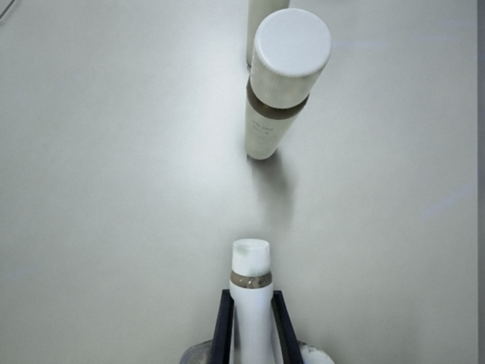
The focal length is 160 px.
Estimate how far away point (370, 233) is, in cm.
11.2
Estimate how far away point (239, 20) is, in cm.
13.2
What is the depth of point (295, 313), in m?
0.105
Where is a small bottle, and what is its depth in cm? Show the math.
Position in the image: (271, 111)
Opposite edges: (250, 69), (308, 99)
Size in the image = sqrt((308 - 250)^2 + (99 - 69)^2) = 65 px
Physical size: about 2.3 cm
Distance from the camera = focal length * physical size / size in the image = 160 * 2.3 / 65 = 5.7 cm
